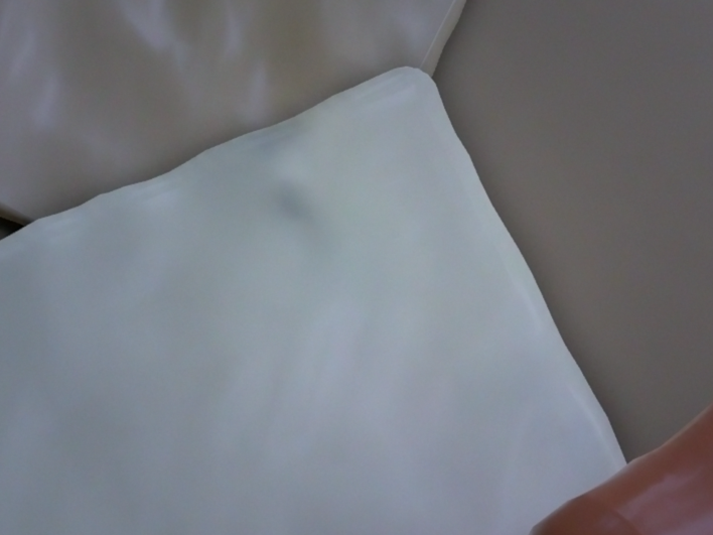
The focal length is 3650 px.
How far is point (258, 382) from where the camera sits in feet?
1.713

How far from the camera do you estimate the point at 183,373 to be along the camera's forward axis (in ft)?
1.709

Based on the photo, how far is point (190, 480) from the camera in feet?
1.693

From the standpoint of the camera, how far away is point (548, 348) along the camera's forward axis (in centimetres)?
53.0

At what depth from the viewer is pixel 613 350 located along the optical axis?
1.782ft

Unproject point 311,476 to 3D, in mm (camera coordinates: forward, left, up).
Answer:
(519, 6, -30)

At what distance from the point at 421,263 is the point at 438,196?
0.035ft

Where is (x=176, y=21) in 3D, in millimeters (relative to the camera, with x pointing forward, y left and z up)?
(548, 27, 37)

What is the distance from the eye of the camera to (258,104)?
545mm

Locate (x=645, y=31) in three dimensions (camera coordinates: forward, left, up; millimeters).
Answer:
(562, -44, 36)

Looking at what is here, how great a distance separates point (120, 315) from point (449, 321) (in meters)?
0.048

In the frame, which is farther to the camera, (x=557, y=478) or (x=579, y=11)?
(x=579, y=11)

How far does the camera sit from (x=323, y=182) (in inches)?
20.97

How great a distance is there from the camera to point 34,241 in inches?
20.64

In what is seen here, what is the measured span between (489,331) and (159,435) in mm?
51

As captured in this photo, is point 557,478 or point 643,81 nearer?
point 557,478

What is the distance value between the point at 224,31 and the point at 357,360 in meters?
0.057

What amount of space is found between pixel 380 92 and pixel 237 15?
2.7cm

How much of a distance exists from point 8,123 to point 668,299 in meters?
0.102

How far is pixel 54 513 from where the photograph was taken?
512 mm
